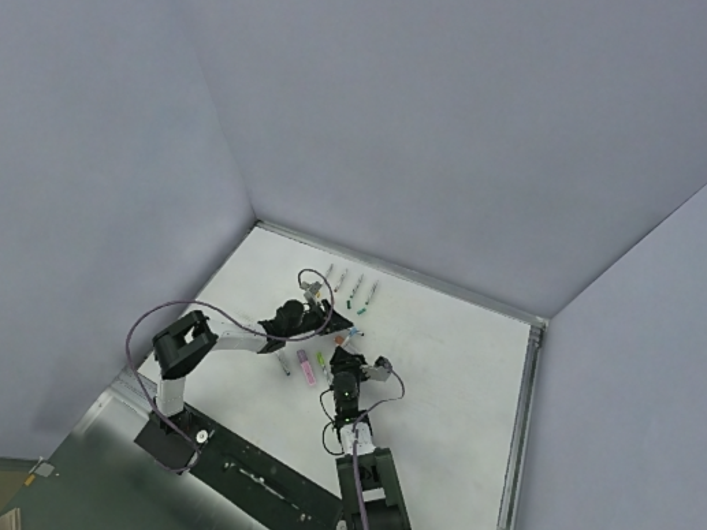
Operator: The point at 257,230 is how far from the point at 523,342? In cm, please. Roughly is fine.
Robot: 107
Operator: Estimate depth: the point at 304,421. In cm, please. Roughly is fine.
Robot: 88
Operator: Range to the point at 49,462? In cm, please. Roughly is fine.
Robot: 78
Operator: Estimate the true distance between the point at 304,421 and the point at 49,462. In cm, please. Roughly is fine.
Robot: 74
